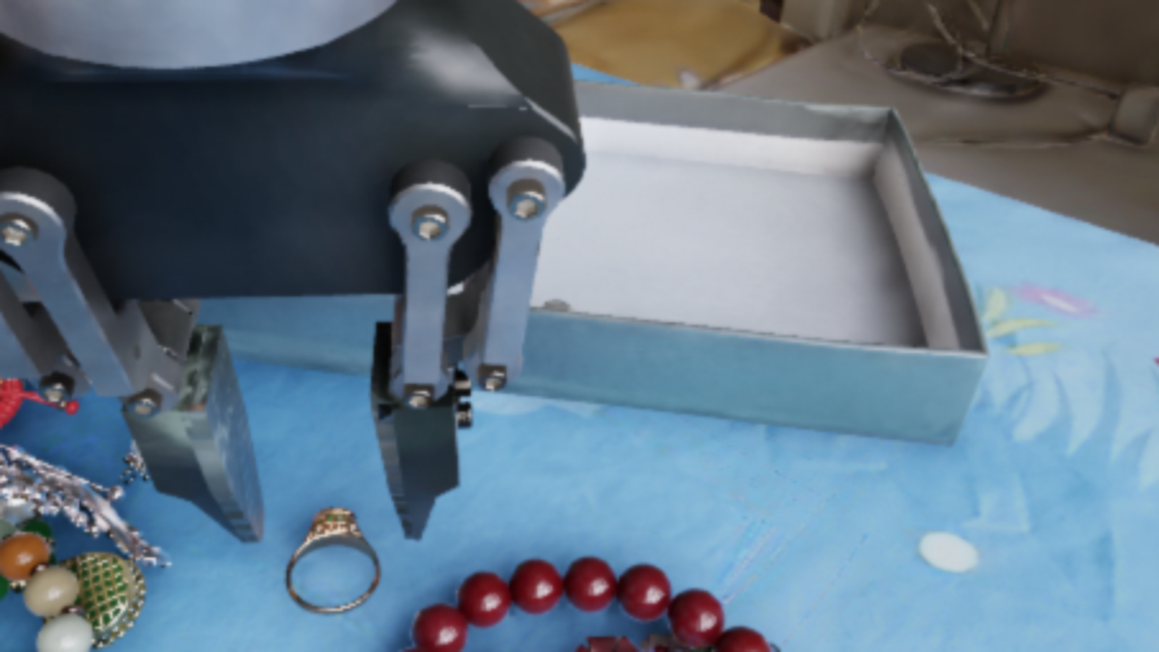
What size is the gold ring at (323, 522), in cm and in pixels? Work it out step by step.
Real size ≈ 2.4 cm
Edge pixels: (311, 613), (359, 526)
Size in pixels = √((359 − 311)² + (613 − 526)²) = 99 px
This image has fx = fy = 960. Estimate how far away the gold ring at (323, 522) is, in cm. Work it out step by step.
Distance from the camera = focal length × real size ÷ size in pixels = 960 × 2.4 ÷ 99 = 23.3 cm
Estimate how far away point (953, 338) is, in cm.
28.8
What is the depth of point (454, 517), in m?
0.245
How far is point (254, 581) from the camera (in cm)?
22.6
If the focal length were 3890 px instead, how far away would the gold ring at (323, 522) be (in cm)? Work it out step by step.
Distance from the camera = focal length × real size ÷ size in pixels = 3890 × 2.4 ÷ 99 = 94.3 cm
